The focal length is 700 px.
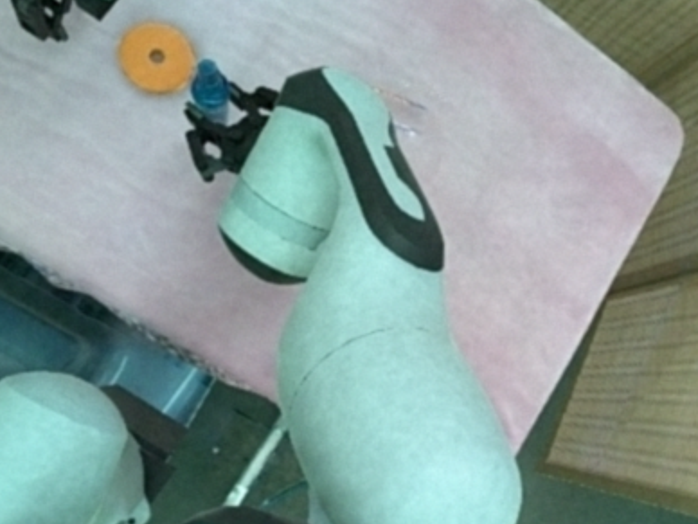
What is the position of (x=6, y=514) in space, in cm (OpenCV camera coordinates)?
(-21.6, 16.3, 48.2)

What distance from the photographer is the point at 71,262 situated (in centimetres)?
90.0

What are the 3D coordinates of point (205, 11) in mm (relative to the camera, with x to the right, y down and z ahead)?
(-178, -323, 971)

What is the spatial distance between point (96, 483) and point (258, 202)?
0.775 ft

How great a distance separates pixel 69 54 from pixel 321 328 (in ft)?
2.267

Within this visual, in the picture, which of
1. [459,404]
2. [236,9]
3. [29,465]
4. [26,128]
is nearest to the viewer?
[459,404]

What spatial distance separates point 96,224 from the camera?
91.1 cm

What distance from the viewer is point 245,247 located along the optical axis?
23.06 inches

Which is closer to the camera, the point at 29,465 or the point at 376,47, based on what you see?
the point at 29,465

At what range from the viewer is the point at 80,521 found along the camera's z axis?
1.697ft

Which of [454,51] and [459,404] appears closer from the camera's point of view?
[459,404]

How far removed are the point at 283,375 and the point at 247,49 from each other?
0.669 m

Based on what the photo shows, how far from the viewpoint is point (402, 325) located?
1.258 feet

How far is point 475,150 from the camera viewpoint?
1.004 m

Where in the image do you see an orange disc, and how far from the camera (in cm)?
(180, 62), 94.1 cm

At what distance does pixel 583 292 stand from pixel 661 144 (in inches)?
11.01

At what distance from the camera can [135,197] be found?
92.2 centimetres

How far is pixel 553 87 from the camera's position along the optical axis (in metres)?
1.039
